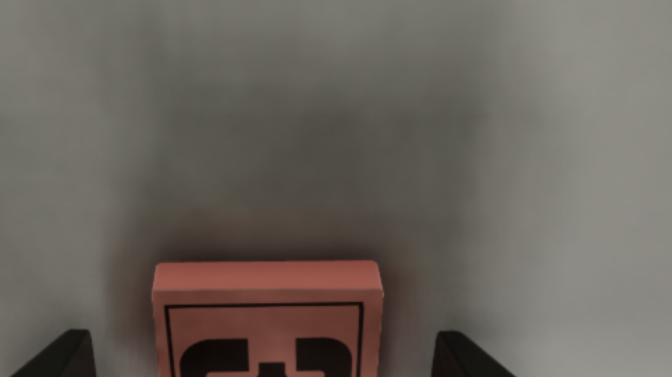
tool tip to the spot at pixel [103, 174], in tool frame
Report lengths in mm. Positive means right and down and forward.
-21, -24, 9
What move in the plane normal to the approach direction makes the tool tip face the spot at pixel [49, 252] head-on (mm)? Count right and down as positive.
-29, -12
